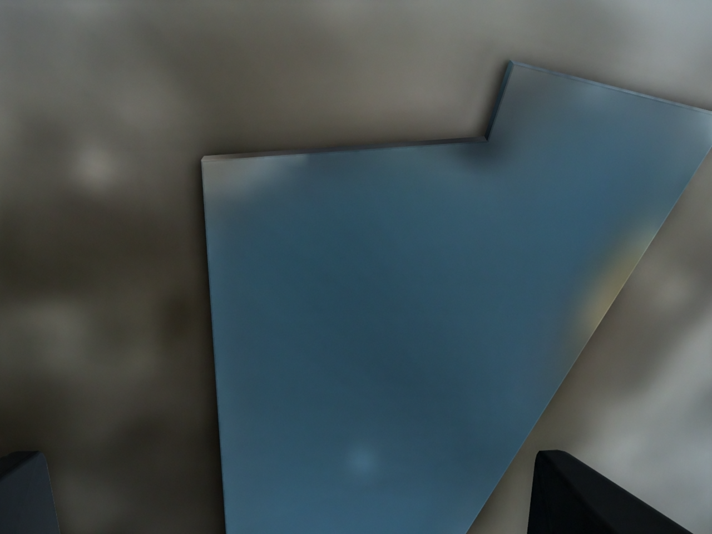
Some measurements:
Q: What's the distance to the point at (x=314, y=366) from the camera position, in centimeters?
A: 8.5 centimeters
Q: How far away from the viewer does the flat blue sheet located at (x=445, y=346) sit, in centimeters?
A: 8.4 centimeters
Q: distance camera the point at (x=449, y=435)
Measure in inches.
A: 3.5 inches
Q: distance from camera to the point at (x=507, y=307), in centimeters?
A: 8.2 centimeters
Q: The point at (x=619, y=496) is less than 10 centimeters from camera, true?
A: yep
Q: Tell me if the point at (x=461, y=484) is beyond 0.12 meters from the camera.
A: nope
